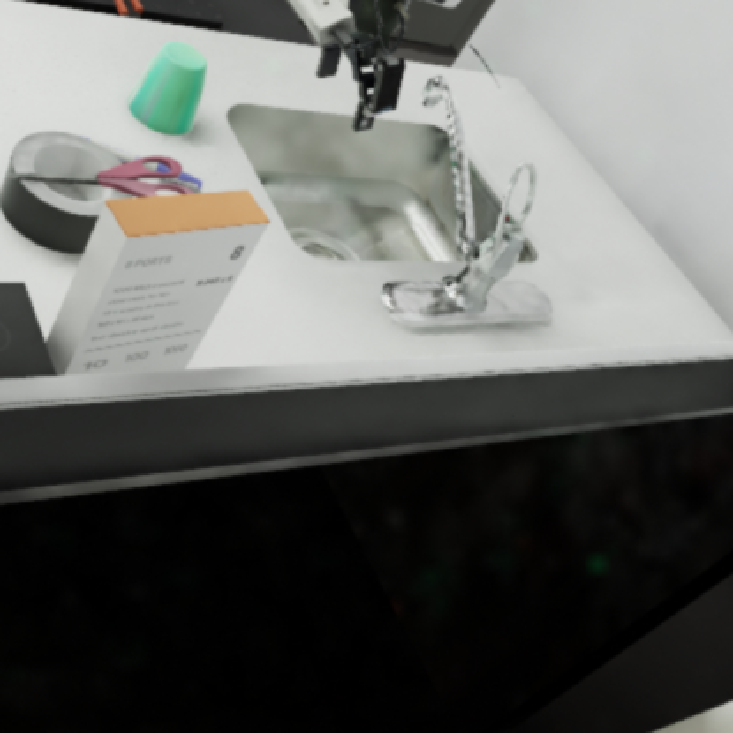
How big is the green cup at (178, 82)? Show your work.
Real span ≈ 9.9 cm
Opposite edges: (149, 128), (198, 51)
Apparent span = √((198 - 149)² + (128 - 51)²) = 91 px
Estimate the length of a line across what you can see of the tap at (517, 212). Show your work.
Real span ≈ 11.3 cm
Opposite edges: (485, 273), (536, 177)
Apparent span = √((536 - 485)² + (273 - 177)²) = 109 px
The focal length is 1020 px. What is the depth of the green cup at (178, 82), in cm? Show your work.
Depth = focal length × real span / apparent span = 1020 × 9.9 / 91 = 111.0 cm
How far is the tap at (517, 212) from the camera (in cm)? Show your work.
Depth = focal length × real span / apparent span = 1020 × 11.3 / 109 = 105.7 cm
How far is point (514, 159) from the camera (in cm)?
143.1
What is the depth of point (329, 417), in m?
0.84
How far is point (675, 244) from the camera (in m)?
1.42
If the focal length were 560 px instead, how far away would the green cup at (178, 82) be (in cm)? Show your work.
Depth = focal length × real span / apparent span = 560 × 9.9 / 91 = 60.9 cm
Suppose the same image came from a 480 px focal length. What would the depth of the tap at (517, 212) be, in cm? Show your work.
Depth = focal length × real span / apparent span = 480 × 11.3 / 109 = 49.8 cm
